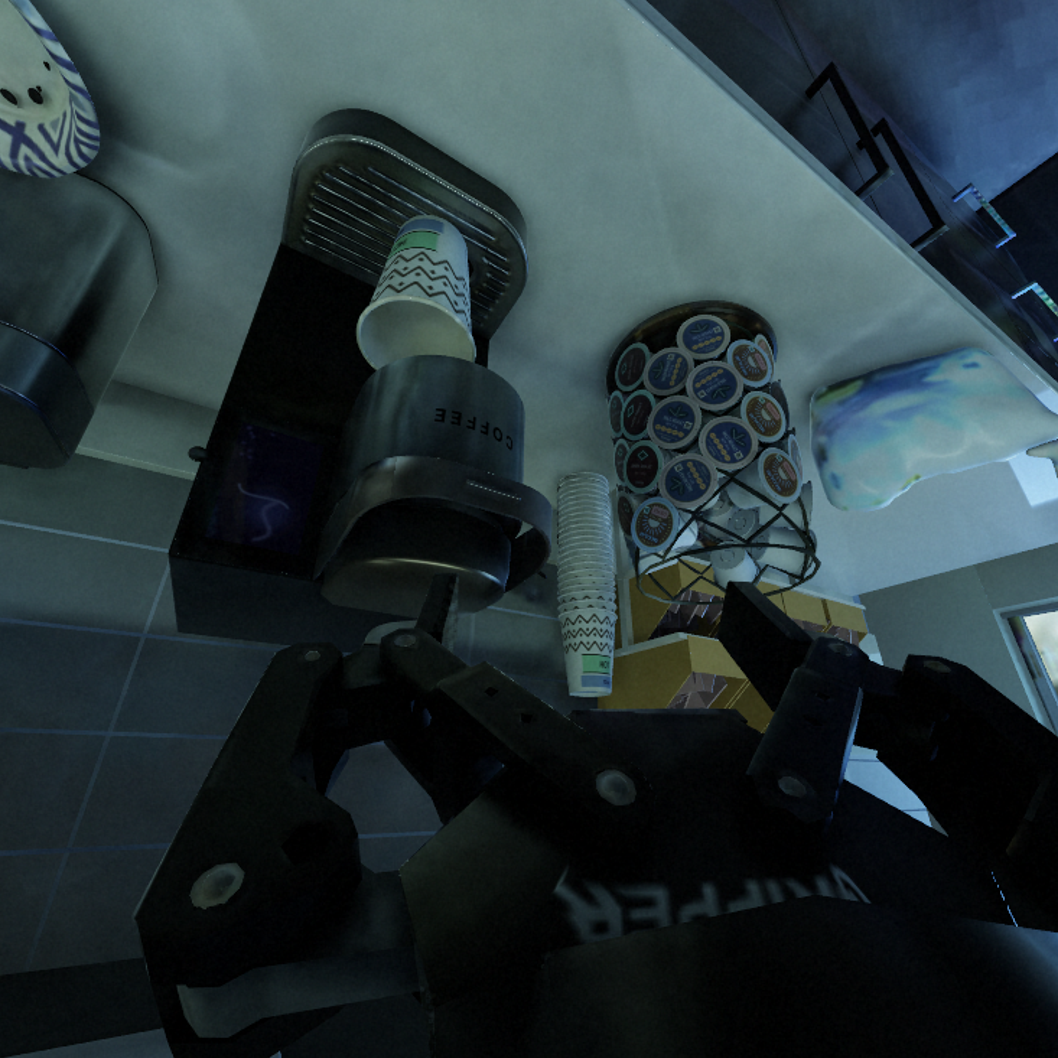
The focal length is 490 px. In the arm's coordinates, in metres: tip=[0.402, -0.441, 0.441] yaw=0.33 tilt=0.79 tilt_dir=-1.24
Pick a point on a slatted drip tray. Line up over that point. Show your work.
Slatted drip tray: at (344, 192)
Where the gripper would land: (563, 57)
Offset right in the picture ≈ -0.161 m
Offset up in the picture ≈ -0.078 m
Picture right, in the arm's axes = (cos(yaw), sin(yaw)) = (cos(0.33), sin(0.33)) = (0.946, 0.324)
Picture up, in the arm's axes = (-sin(yaw), cos(yaw)) = (-0.324, 0.946)
Move = offset right · picture right + offset up · picture up = -0.161 · (0.946, 0.324) + (-0.078) · (-0.324, 0.946) = (-0.127, -0.126) m
Target = tip + move = (0.402, -0.441) + (-0.127, -0.126) = (0.275, -0.567) m
Distance to move = √((-0.127)² + (-0.126)²) = 0.179 m
Lined up before moving (within 0.02 m)? 0.179 ≥ 0.02, so no
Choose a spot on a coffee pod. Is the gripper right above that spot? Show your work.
Coffee pod: at (707, 393)
Where the gripper would land: (563, 57)
Offset right in the picture ≈ 0.158 m
Offset up in the picture ≈ -0.183 m
Picture right, in the arm's axes = (cos(yaw), sin(yaw)) = (cos(0.33), sin(0.33)) = (0.946, 0.324)
Picture up, in the arm's axes = (-sin(yaw), cos(yaw)) = (-0.324, 0.946)
Move = offset right · picture right + offset up · picture up = 0.158 · (0.946, 0.324) + (-0.183) · (-0.324, 0.946) = (0.209, -0.122) m
Target = tip + move = (0.402, -0.441) + (0.209, -0.122) = (0.611, -0.563) m
Distance to move = √(0.209² + (-0.122)²) = 0.242 m
Lined up (within 0.02 m)? 0.242 ≥ 0.02, so no
